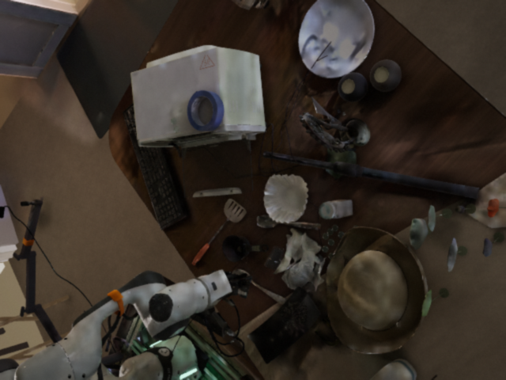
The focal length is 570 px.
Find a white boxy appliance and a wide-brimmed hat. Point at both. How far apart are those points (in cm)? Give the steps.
White boxy appliance: at (211, 69), depth ≈ 151.2 cm
Wide-brimmed hat: at (360, 303), depth ≈ 136.3 cm
Offset in the image plane ≈ 70.0 cm
Depth offset = 151.2 - 136.3 = 14.9 cm
Distance = sqrt(offset in the image plane^2 + depth offset^2) = sqrt(70.0^2 + 14.9^2) = 71.6 cm
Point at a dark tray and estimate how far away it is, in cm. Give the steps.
Location: (289, 324)
Opposite edges: (273, 314), (298, 339)
Span in the image = sqrt((298 - 273)^2 + (339 - 314)^2) = 35 px
True span ≈ 10.3 cm
Distance = focal length * true span / span in the image = 570 * 10.3 / 35 = 167.7 cm
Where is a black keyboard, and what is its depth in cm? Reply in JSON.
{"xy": [163, 179], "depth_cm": 190.5}
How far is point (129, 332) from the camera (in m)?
2.04
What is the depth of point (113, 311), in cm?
141.6
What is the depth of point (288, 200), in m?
1.63
